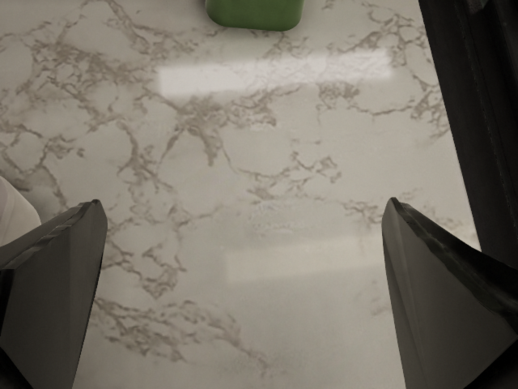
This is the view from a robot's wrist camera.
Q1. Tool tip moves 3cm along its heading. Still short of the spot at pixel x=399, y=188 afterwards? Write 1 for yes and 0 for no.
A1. 1

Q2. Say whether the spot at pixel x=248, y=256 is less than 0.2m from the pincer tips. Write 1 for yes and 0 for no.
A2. 1

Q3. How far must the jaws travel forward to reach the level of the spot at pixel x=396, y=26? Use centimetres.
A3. Estimated 13.8cm.

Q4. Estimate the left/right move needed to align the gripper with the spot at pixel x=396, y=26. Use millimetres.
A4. Just about 73mm to the right.

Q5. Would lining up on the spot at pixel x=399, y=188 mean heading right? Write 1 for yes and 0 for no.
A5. 1

